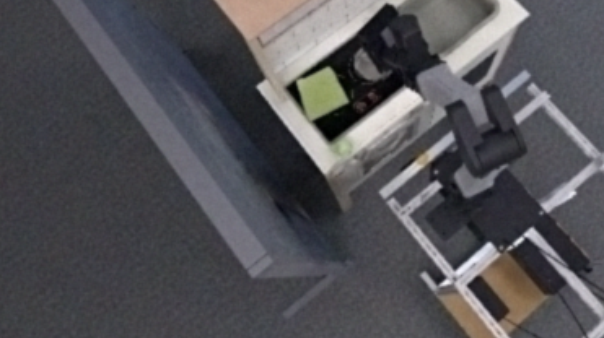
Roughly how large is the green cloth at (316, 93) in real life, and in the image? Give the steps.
Real span: about 10.3 cm
Opposite edges: (301, 102), (340, 82)
Span in pixels = sqrt((340 - 301)^2 + (102 - 82)^2) = 44 px
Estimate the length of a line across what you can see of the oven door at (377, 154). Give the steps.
Real span: about 31.7 cm
Opposite edges: (342, 183), (432, 111)
Span in pixels = sqrt((432 - 342)^2 + (183 - 111)^2) = 115 px
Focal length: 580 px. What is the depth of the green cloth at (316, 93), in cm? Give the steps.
Depth = focal length * real span / span in pixels = 580 * 10.3 / 44 = 135.8 cm
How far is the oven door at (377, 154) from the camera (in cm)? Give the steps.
Depth = focal length * real span / span in pixels = 580 * 31.7 / 115 = 159.9 cm
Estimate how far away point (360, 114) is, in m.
1.370
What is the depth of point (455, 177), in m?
1.145
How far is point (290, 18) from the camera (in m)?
1.108
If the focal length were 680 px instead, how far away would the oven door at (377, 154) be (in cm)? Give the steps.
Depth = focal length * real span / span in pixels = 680 * 31.7 / 115 = 187.4 cm
